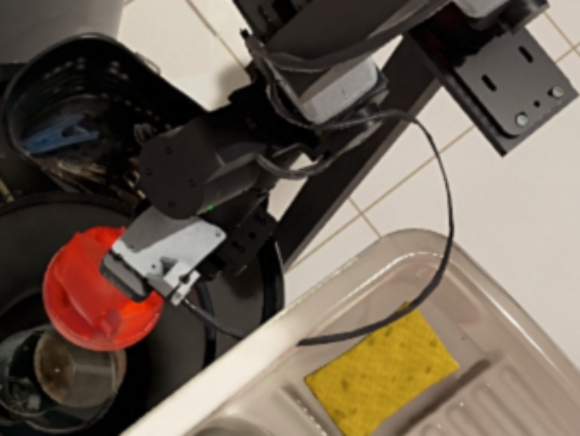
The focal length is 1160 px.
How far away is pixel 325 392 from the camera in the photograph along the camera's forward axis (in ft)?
2.860

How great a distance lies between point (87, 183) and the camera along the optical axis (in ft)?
4.218

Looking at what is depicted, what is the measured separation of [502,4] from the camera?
74.4cm

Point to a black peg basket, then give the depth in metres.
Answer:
(50,82), 1.247 metres

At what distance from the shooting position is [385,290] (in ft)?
2.943

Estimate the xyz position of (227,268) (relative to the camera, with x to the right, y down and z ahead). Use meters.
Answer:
(-0.071, 0.056, 1.307)

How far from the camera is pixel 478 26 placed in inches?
30.01

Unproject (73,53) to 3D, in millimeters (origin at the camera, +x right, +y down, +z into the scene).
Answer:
(-227, -173, 1230)

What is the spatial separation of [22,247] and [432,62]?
45.3 cm

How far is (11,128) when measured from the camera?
1.191 m

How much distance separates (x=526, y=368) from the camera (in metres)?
0.865

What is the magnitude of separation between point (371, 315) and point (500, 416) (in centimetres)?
12.4

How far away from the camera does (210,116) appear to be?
0.732 meters

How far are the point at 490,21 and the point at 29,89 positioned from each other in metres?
0.604

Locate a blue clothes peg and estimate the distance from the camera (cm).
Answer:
[51, 133], 128.3 cm

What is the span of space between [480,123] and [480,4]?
0.171m
